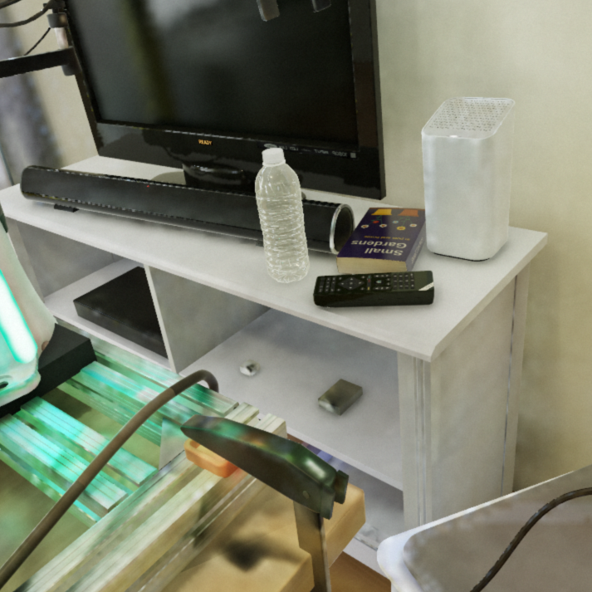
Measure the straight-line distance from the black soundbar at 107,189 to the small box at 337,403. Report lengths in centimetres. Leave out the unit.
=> 60.1
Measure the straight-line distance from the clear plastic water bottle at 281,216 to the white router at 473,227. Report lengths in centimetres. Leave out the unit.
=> 27.0
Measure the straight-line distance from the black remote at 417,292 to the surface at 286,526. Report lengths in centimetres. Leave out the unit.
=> 48.2
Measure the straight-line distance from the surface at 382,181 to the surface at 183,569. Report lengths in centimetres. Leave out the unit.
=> 79.2
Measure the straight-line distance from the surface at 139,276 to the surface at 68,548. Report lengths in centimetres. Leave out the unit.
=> 126.4
